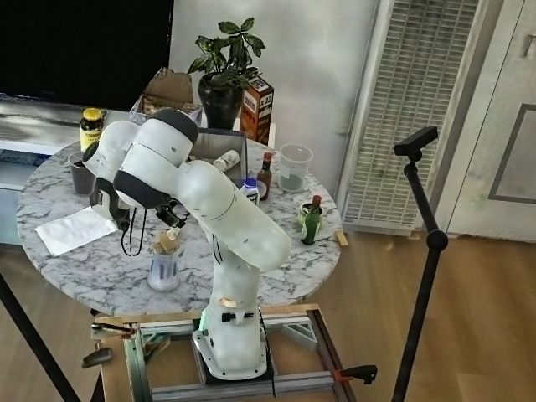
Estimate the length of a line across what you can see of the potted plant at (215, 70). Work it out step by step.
True size ≈ 26.1 cm
Edge pixels: (190, 67), (258, 76)
Size in pixels = √((258 − 190)² + (76 − 67)²) = 69 px
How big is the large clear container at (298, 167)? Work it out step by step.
True size ≈ 16.8 cm
Edge pixels: (284, 189), (299, 144)
Size in pixels = √((299 − 284)² + (189 − 144)²) = 47 px
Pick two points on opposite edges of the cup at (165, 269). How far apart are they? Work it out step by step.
True size ≈ 8.0 cm
Edge pixels: (150, 271), (178, 269)
Size in pixels = √((178 − 150)² + (271 − 269)²) = 28 px
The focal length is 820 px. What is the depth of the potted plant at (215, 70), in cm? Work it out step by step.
Depth = focal length × true size ÷ size in pixels = 820 × 26.1 ÷ 69 = 310.2 cm
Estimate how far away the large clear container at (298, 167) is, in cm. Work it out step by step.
Depth = focal length × true size ÷ size in pixels = 820 × 16.8 ÷ 47 = 293.1 cm
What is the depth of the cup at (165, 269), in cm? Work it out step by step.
Depth = focal length × true size ÷ size in pixels = 820 × 8.0 ÷ 28 = 234.3 cm
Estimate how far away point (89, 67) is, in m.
3.220
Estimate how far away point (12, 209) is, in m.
3.299
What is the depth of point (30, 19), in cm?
312.2
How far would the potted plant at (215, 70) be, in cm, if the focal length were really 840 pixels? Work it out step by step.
Depth = focal length × true size ÷ size in pixels = 840 × 26.1 ÷ 69 = 317.7 cm
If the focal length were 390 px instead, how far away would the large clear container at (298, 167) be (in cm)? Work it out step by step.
Depth = focal length × true size ÷ size in pixels = 390 × 16.8 ÷ 47 = 139.4 cm
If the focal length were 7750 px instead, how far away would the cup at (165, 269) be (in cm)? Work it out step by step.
Depth = focal length × true size ÷ size in pixels = 7750 × 8.0 ÷ 28 = 2214.3 cm
